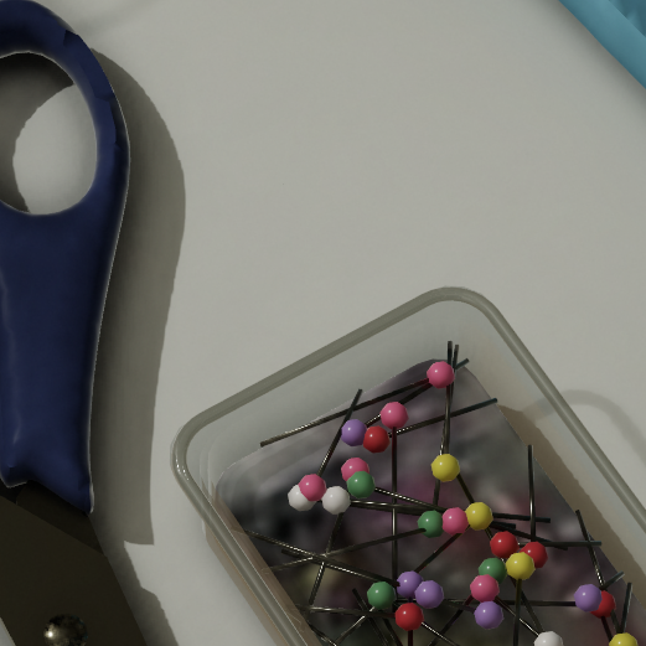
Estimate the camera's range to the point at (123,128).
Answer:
55.3 centimeters.
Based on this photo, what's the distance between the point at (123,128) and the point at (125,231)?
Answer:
1.5 centimeters.
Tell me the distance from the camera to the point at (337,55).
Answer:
57.2 centimeters.
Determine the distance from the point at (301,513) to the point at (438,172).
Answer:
6.6 centimeters.
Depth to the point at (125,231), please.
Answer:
55.5 centimeters.
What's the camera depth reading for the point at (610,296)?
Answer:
55.5 centimeters.
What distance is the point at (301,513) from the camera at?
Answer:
52.4 centimeters.
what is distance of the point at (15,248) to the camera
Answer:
53.9 centimeters.
